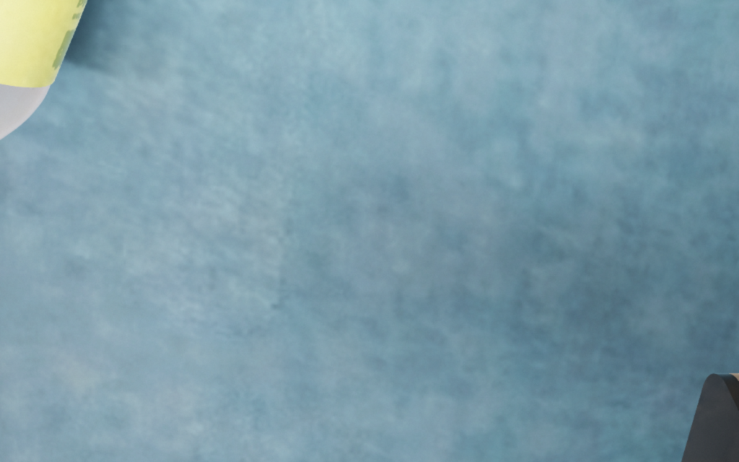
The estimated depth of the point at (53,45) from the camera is 8.9 in.
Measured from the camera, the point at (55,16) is 8.7 in away.
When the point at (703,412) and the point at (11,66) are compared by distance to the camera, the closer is the point at (703,412).
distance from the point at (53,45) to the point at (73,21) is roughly 0.4 in
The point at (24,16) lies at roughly 8.4 in from the camera.
